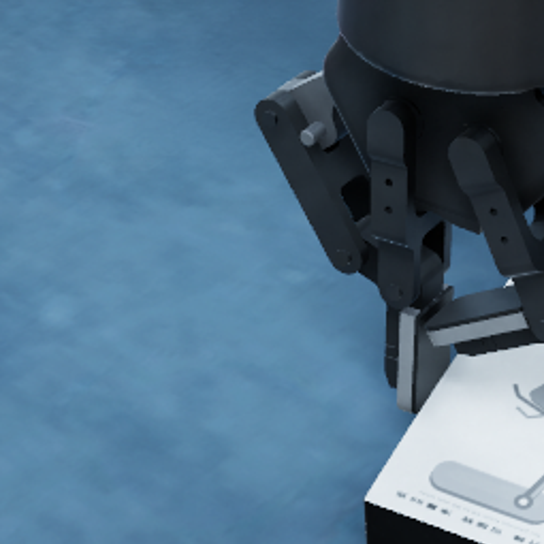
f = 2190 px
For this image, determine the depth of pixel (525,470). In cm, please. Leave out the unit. 65.6
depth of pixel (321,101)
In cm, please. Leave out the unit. 65.0
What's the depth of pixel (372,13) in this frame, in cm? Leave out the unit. 58.8
